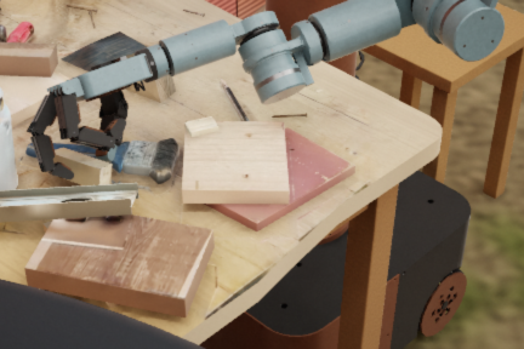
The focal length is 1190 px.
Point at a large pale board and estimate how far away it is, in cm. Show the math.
Pixel: (215, 159)
Opposite edges: (183, 162), (287, 162)
Apparent size = 287 − 183 = 104 px
Physical size ≈ 13.2 cm
Depth = focal length × physical size ÷ apparent size = 1190 × 13.2 ÷ 104 = 151.0 cm
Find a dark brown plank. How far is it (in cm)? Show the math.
Pixel: (121, 261)
Opposite edges: (40, 241), (203, 274)
Apparent size = √((203 − 40)² + (274 − 241)²) = 166 px
Physical size ≈ 19.5 cm
Depth = focal length × physical size ÷ apparent size = 1190 × 19.5 ÷ 166 = 139.8 cm
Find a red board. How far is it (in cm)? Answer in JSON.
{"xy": [315, 178], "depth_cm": 152.0}
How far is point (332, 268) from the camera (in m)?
2.096
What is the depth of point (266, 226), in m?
1.464
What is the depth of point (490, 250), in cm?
256.6
